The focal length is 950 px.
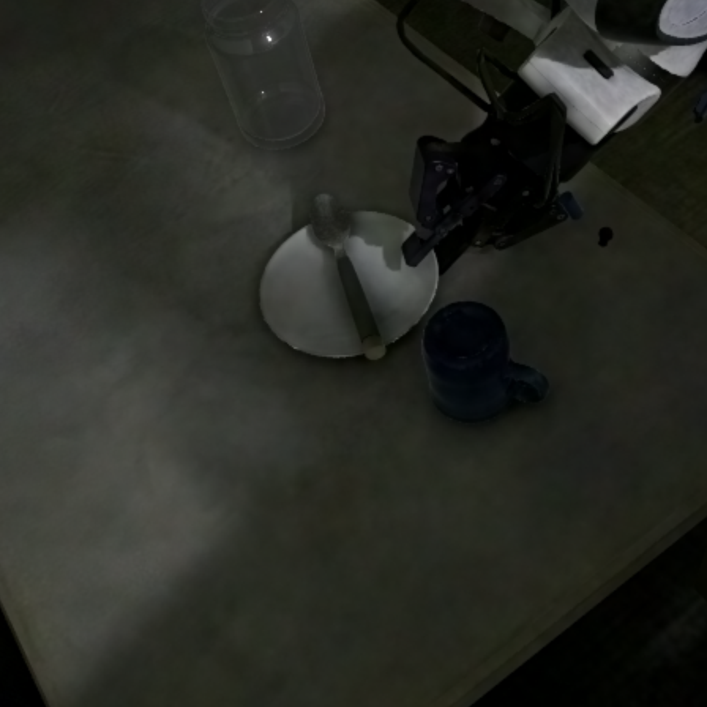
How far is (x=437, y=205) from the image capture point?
0.684 metres

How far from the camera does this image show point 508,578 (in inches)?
23.29

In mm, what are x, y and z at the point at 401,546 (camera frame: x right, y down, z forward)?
(31, 126, 617)

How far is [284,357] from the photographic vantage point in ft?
2.356

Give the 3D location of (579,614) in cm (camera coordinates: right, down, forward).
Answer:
(14.2, 16.4, 59.2)

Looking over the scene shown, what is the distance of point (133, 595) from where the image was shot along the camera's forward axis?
0.634 metres

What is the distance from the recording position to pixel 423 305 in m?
0.702

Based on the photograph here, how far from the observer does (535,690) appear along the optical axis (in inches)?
38.33

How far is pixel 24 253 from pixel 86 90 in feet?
0.674

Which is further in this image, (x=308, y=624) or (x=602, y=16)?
(x=308, y=624)

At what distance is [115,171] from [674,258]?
49.5cm

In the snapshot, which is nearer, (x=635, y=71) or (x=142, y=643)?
(x=635, y=71)

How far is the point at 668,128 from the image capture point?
53.54 inches

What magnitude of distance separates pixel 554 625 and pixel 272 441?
233mm

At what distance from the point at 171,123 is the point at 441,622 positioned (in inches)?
21.20

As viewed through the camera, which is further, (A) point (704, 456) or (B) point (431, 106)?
(B) point (431, 106)

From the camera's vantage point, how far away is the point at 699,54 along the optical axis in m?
0.569
